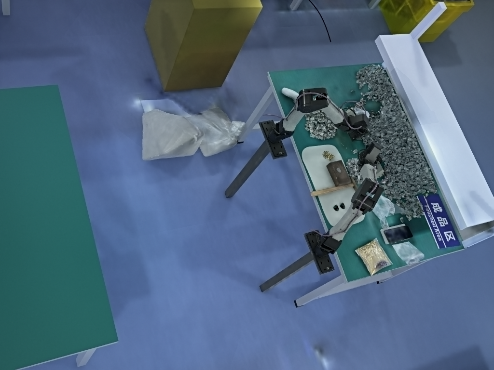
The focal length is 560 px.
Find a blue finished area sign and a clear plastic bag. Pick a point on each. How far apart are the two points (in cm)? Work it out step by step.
Blue finished area sign: pixel (447, 232), depth ≈ 299.8 cm
Clear plastic bag: pixel (412, 253), depth ≈ 283.7 cm
Gap in the image plane ≈ 25.3 cm
Depth gap = 299.8 − 283.7 = 16.1 cm
Distance = √(gap in the image plane² + depth gap²) = √(25.3² + 16.1²) = 30.0 cm
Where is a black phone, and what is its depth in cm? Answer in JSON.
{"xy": [393, 234], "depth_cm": 284.5}
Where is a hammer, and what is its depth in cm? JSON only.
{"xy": [335, 189], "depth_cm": 284.3}
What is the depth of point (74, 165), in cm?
244.9
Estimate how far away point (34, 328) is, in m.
2.130
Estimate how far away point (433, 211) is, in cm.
302.6
